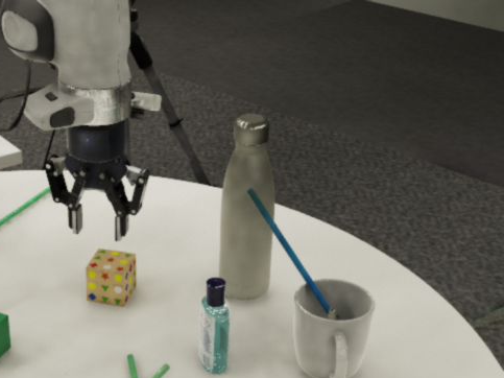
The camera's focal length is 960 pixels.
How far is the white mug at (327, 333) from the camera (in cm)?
111.2
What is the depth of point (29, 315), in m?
1.26
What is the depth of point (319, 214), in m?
3.09
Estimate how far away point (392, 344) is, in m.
1.21
